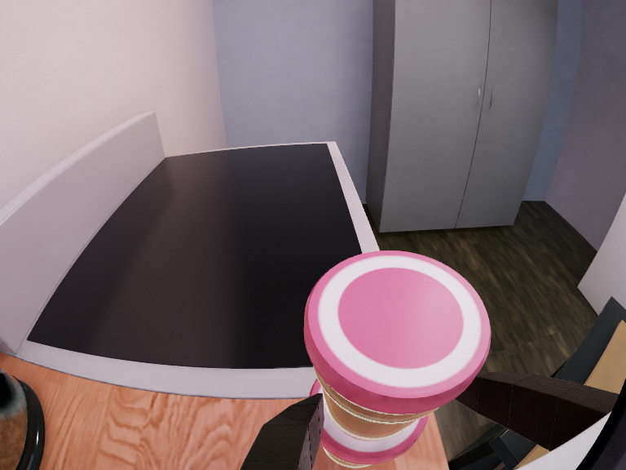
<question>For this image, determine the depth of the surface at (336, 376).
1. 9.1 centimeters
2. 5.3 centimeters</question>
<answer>1</answer>
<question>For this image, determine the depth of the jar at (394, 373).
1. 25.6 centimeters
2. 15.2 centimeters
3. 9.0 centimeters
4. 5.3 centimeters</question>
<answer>3</answer>
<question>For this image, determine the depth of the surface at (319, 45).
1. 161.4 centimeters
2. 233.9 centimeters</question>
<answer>1</answer>
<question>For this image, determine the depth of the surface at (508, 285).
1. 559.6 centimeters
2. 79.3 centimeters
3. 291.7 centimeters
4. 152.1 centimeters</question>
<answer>4</answer>
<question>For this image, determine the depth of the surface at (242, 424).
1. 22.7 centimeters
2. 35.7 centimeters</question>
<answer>1</answer>
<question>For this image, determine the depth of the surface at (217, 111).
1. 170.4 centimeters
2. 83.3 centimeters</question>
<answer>1</answer>
